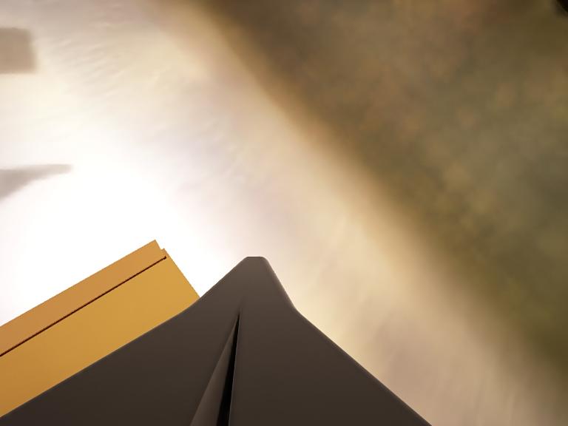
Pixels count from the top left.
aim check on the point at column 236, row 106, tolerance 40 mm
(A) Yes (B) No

A

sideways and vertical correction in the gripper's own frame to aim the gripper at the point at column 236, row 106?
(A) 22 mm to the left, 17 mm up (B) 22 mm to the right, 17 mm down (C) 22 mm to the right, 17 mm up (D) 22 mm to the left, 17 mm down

D

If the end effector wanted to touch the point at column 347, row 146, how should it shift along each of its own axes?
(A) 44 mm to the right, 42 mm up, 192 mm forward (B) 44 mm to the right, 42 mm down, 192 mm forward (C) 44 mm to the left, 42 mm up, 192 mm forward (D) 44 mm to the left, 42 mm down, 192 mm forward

B

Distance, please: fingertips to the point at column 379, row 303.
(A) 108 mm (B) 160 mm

B

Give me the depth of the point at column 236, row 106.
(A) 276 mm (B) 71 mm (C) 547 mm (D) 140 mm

A

